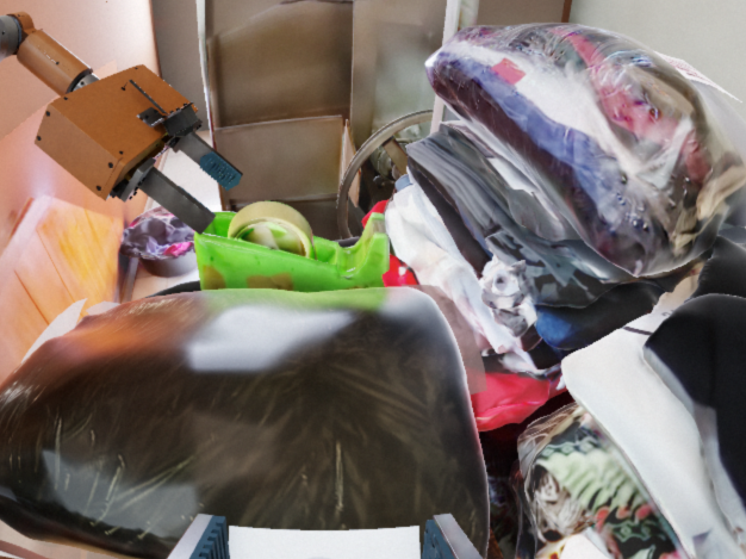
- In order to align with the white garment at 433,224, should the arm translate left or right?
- Should be right.
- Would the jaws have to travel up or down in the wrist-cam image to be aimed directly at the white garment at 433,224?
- I'd say up.
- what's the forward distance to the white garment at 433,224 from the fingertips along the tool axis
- Looks like 0.240 m.
